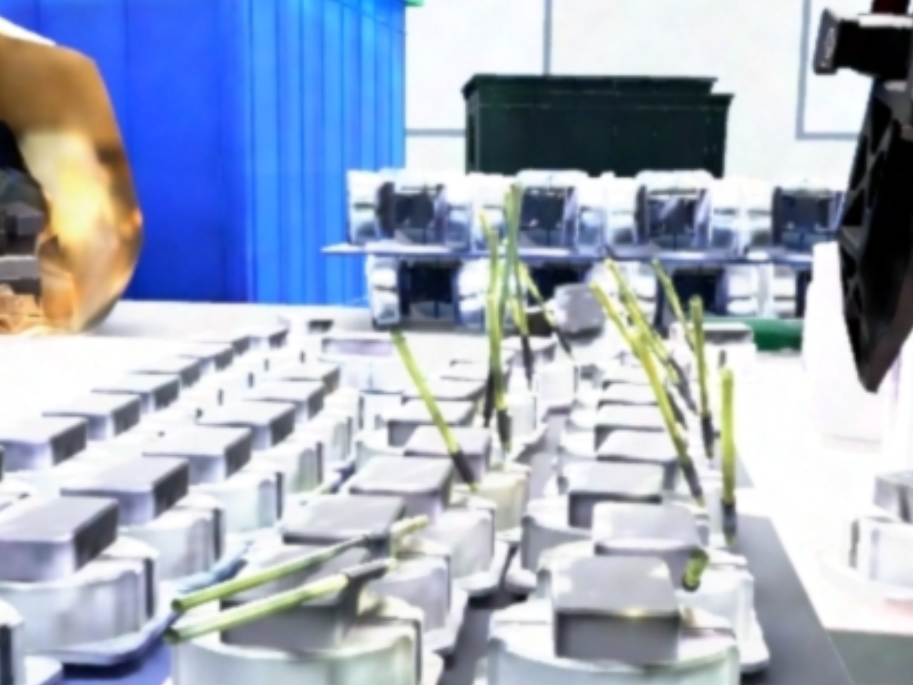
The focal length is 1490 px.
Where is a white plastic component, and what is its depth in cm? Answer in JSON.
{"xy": [701, 229], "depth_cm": 92.1}
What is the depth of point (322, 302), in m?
1.37
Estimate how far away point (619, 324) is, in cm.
39.4
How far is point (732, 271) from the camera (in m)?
0.93
